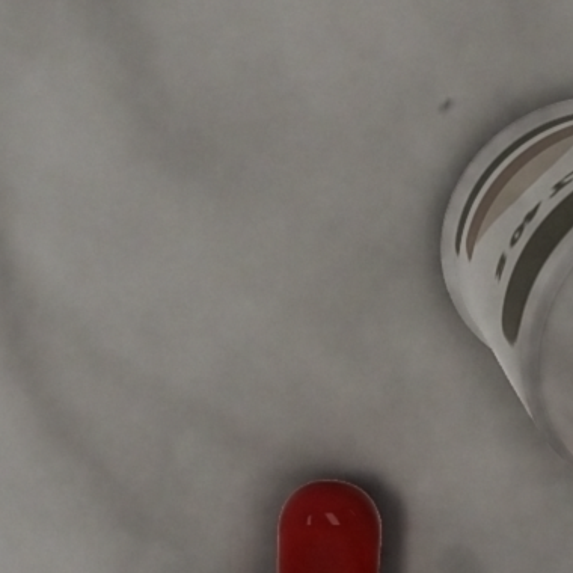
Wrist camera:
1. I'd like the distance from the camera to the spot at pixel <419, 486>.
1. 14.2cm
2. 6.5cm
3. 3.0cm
1.
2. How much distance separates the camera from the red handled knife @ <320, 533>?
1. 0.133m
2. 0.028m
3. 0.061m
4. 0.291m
1.
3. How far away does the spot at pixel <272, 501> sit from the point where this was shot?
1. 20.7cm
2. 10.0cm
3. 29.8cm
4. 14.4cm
4.
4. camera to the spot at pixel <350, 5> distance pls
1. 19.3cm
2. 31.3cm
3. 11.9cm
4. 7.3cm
3.
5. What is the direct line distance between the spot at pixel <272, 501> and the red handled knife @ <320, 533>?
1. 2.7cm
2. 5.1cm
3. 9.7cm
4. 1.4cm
4.
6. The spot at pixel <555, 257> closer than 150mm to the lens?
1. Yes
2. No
1.
